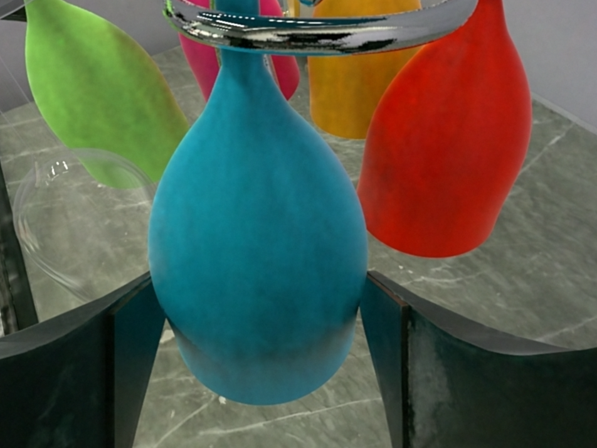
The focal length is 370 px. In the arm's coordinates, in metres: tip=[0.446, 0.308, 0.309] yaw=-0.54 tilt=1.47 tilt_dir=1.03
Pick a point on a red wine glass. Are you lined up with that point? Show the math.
Red wine glass: at (481, 110)
Where the gripper would land, going straight down: (291, 391)
Error right in the picture ≈ 0.091 m
Error up in the picture ≈ 0.057 m
Picture right, in the arm's axes = (cos(yaw), sin(yaw)) = (cos(-0.54), sin(-0.54)) = (0.858, -0.514)
Picture up, in the arm's axes = (-sin(yaw), cos(yaw)) = (0.514, 0.858)
Move = error right × picture right + error up × picture up = 0.091 × (0.858, -0.514) + 0.057 × (0.514, 0.858) = (0.107, 0.002) m
Goal = tip + move = (0.446, 0.308) + (0.107, 0.002) = (0.553, 0.310) m
Length of the move = √(0.107² + 0.002²) = 0.107 m
Lined up (within 0.02 m)? 0.107 ≥ 0.02, so no
